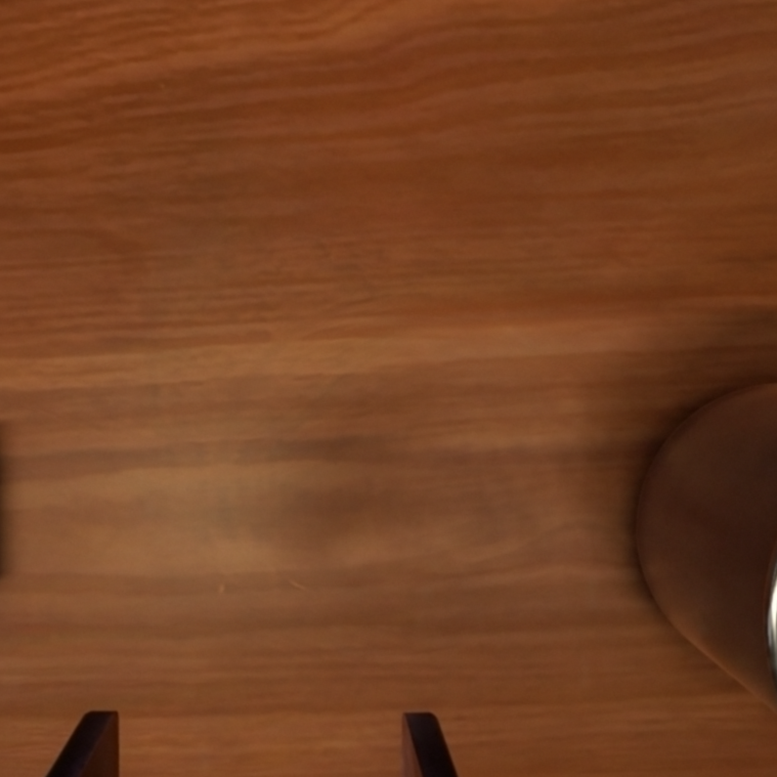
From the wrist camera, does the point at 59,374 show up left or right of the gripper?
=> left
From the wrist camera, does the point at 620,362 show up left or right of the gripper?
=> right
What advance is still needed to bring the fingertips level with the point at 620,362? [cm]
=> Approx. 7.1 cm.
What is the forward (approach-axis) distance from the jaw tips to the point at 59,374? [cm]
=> Still 7.4 cm.
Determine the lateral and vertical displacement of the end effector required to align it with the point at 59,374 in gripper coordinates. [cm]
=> Move the gripper 7.0 cm left and 7.5 cm up.
